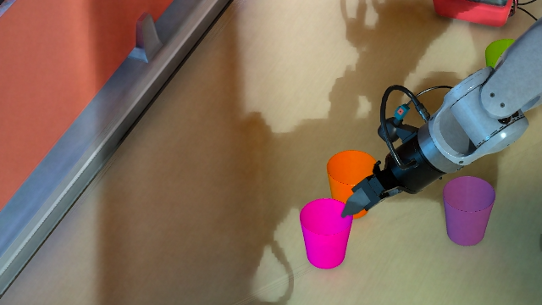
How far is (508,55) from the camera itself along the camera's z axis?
7.056 ft

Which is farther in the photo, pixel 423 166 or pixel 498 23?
pixel 498 23

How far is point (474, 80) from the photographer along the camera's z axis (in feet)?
7.04

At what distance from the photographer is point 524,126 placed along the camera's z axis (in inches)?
84.61

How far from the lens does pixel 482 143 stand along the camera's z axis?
215.2cm

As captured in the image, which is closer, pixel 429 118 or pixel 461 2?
pixel 429 118

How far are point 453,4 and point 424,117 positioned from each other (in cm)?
63.4

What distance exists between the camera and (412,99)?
7.344ft

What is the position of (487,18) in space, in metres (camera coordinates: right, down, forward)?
(0.366, -0.227, 2.821)

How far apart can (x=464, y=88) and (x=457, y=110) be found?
0.03 meters

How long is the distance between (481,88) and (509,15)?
0.74m

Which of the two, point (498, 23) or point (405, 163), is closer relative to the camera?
point (405, 163)

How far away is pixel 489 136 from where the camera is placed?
2142 millimetres

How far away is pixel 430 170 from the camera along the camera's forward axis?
221.9 cm

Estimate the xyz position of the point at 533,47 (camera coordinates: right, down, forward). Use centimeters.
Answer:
(33.9, -13.6, 215.3)

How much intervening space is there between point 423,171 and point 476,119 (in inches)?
4.67

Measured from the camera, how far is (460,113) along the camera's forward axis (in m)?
2.16
